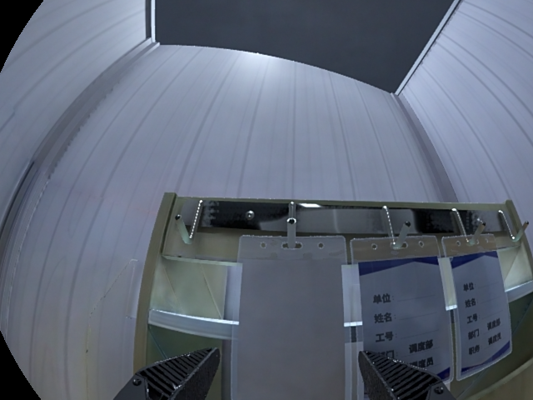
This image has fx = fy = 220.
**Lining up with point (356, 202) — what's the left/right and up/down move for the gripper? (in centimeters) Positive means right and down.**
(+5.8, -9.1)

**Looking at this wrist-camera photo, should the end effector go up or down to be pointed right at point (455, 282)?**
up

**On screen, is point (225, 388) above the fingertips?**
No

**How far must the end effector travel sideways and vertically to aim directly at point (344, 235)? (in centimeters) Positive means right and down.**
(+4.3, -6.6)

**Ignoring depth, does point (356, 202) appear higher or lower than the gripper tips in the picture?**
Higher

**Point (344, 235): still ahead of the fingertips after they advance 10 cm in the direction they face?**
No

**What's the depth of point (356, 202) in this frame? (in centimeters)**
19.3

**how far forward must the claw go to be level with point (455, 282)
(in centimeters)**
0.9

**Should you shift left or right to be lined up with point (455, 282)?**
right

